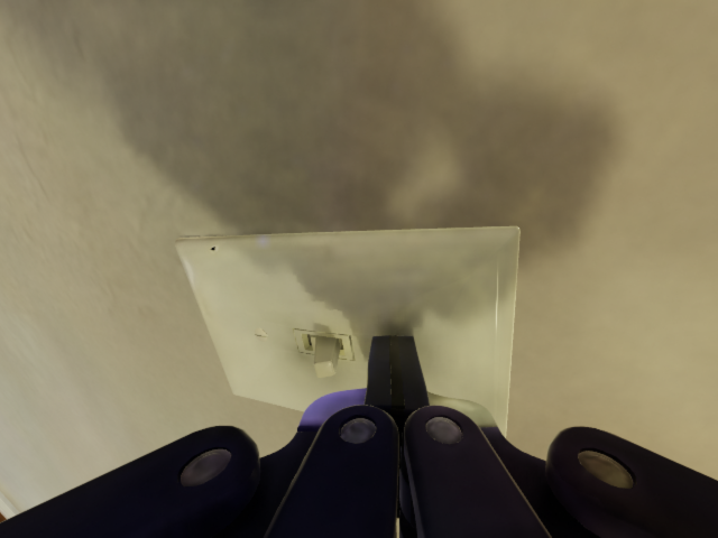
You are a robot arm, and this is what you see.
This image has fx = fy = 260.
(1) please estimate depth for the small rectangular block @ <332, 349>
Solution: approximately 8.8 cm
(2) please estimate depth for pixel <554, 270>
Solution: approximately 6.0 cm
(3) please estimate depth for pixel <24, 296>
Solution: approximately 21.2 cm
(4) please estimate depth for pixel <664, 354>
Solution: approximately 5.6 cm
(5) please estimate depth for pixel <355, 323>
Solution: approximately 8.8 cm
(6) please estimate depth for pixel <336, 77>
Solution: approximately 6.7 cm
